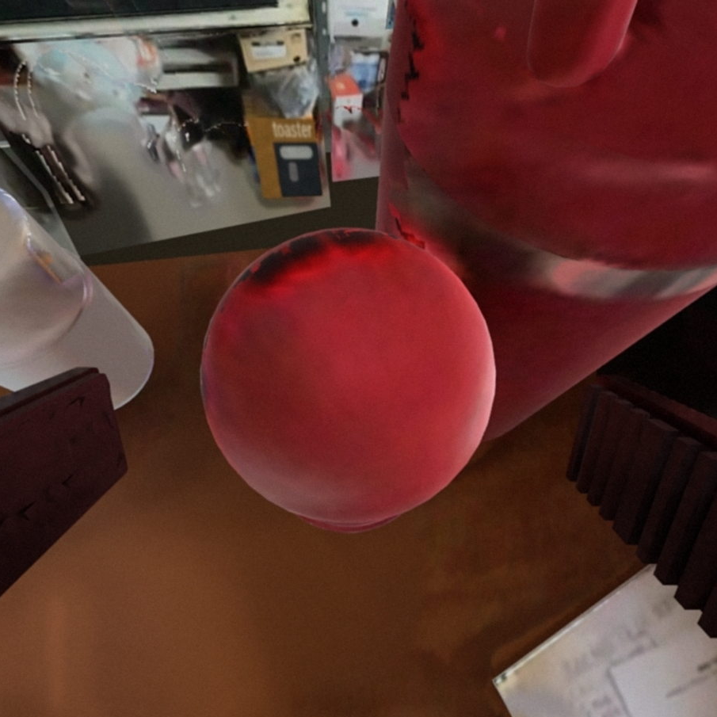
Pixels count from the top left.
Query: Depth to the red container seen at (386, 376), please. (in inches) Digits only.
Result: 2.8
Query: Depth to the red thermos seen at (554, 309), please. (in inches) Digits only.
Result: 4.4
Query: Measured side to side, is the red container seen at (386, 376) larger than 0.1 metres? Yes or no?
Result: no
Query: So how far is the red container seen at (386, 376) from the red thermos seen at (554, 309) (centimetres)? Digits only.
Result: 6.8
